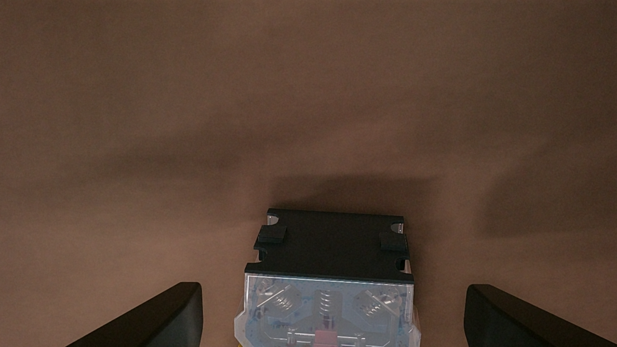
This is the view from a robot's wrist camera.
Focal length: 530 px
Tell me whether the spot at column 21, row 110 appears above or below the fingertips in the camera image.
above
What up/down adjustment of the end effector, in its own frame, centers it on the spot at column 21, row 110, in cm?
3.6 cm up
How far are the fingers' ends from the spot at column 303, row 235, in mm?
17 mm
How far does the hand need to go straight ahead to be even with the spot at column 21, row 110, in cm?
2.9 cm
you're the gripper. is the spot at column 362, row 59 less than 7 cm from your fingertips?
yes
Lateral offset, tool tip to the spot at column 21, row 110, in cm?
7.3 cm to the left
